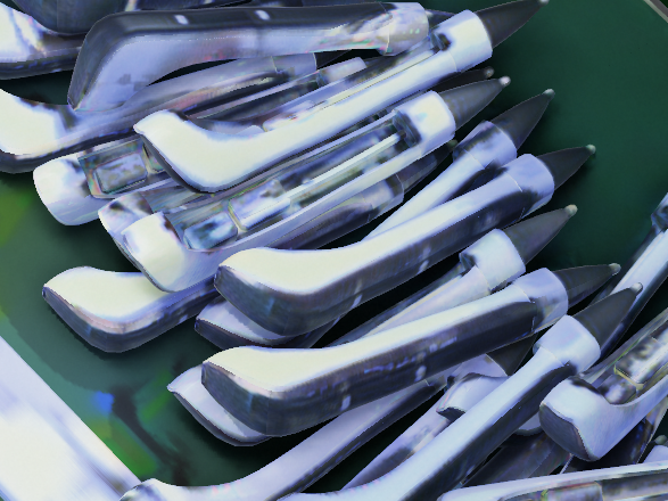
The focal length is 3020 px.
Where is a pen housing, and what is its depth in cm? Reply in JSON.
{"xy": [428, 64], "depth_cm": 123.7}
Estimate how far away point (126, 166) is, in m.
1.235
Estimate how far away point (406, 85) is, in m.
1.235
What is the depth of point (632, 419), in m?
1.185
